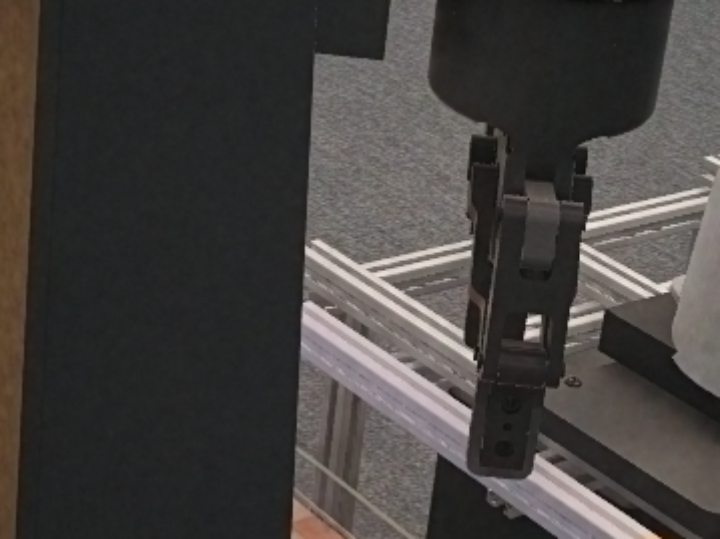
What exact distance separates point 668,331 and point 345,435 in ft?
0.894

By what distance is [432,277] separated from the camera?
1247 millimetres

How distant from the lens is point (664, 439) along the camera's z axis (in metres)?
0.989

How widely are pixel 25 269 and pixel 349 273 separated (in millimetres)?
607

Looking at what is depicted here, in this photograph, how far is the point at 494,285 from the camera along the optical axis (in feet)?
2.068

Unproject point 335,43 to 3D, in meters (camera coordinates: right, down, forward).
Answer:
(-0.007, -0.068, 0.627)

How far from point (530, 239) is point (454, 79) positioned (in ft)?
0.203

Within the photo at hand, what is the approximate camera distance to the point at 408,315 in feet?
3.665

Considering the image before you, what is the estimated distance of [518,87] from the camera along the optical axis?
0.640 meters

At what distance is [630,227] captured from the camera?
133.6 centimetres

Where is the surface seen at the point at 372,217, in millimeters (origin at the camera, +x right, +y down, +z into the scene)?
(15, -64, 2580)

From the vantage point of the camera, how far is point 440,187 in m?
2.694

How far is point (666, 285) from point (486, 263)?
1.956 ft

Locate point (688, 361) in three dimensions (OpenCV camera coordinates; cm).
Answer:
(15.9, 4.5, 100.7)

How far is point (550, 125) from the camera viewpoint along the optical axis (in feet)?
2.111

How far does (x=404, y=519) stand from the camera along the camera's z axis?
1.937 meters
